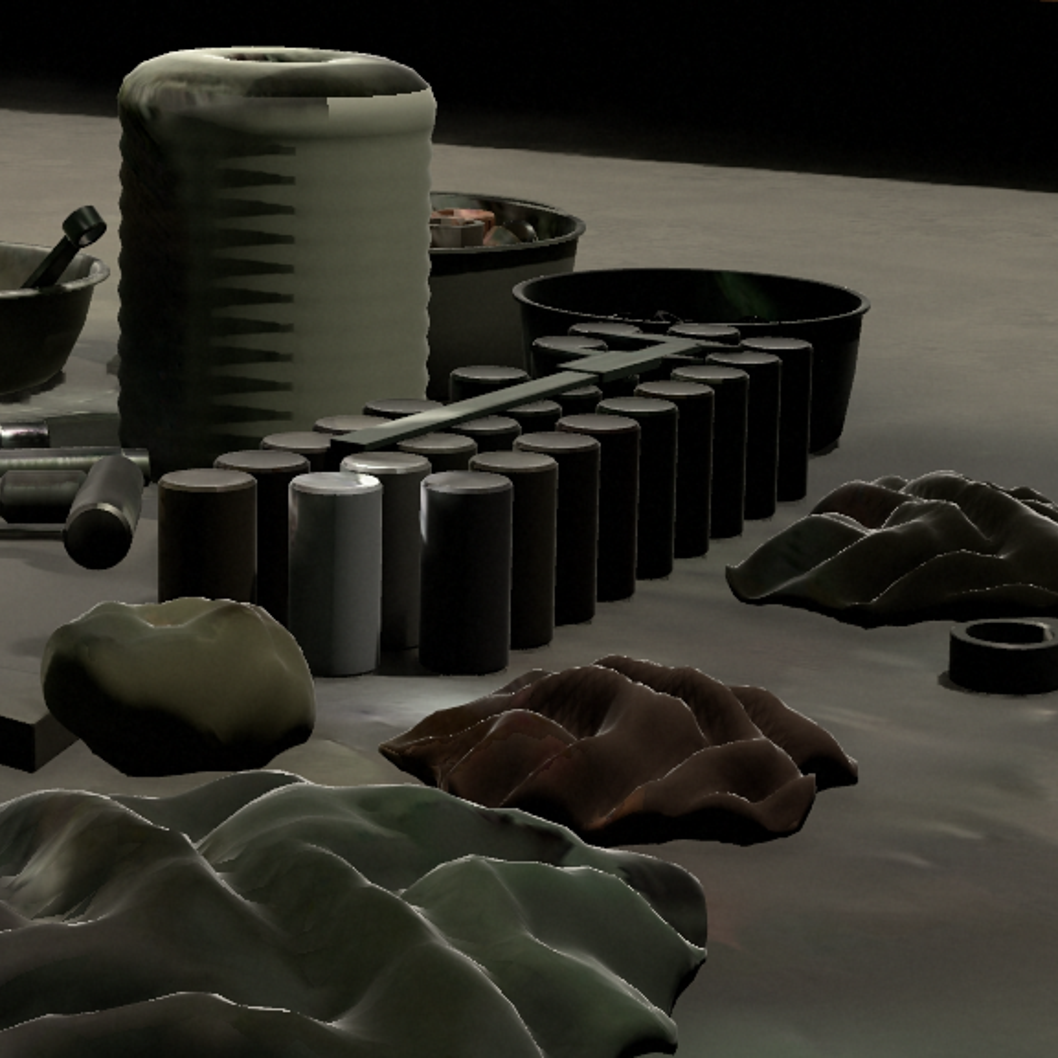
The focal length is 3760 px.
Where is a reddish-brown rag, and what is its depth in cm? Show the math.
Pixel: (574, 755)
Opposite edges: (382, 755), (841, 749)
Size in pixels = √((841 - 382)² + (755 - 749)²) = 459 px
Actual size ≈ 18.3 cm
Depth = focal length · actual size / size in pixels = 3760 · 18.3 / 459 = 149.9 cm
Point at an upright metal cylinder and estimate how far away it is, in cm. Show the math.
Pixel: (324, 619)
Opposite edges: (335, 472), (335, 677)
Size in pixels = 677 - 472 = 205 px
Actual size ≈ 9.1 cm
Depth = focal length · actual size / size in pixels = 3760 · 9.1 / 205 = 166.9 cm
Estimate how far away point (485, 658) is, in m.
1.679
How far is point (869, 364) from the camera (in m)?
2.509
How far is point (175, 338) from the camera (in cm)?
203.5
